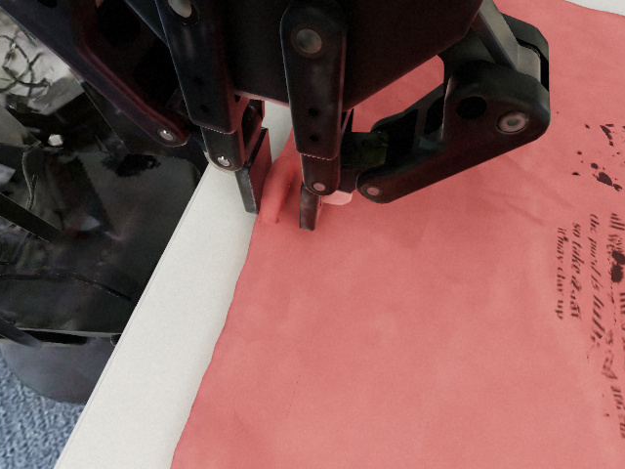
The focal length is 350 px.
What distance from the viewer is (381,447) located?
0.131m

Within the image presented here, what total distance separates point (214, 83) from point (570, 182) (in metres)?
0.195

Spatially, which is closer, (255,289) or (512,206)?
(255,289)

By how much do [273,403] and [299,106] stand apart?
0.110 metres

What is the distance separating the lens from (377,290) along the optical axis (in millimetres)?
155

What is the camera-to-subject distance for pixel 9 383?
2.620 feet

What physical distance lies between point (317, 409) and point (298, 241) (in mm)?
69

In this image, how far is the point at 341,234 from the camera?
163 mm

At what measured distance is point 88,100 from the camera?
0.982 m

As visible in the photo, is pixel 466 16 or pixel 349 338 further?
pixel 349 338

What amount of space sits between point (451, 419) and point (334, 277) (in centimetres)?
7.4

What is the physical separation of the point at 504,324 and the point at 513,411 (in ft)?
0.115

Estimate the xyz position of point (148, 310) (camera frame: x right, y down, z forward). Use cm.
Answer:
(-6.8, 3.2, 15.2)

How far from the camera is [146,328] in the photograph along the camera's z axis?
0.488 feet

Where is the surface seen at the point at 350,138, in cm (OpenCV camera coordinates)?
(1.3, -3.3, 11.9)

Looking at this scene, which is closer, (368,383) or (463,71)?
(463,71)

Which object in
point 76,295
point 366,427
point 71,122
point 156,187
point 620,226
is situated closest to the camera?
point 366,427

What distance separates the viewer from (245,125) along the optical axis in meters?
0.122

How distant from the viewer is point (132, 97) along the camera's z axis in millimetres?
105

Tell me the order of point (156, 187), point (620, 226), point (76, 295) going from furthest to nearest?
point (156, 187) → point (76, 295) → point (620, 226)

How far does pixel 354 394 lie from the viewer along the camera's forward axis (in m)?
0.138

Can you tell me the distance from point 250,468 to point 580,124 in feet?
0.819

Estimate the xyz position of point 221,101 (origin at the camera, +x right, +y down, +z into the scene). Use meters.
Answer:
(-0.022, -0.033, 0.089)
